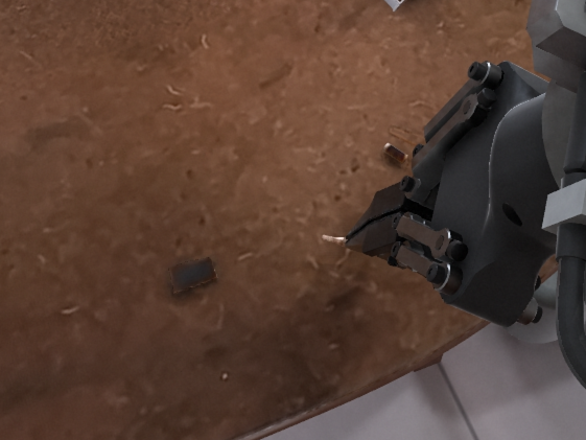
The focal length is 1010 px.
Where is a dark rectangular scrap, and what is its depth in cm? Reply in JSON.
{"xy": [200, 274], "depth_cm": 45.8}
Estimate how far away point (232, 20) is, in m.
0.512
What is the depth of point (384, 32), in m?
0.504
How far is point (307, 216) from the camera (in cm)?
46.8
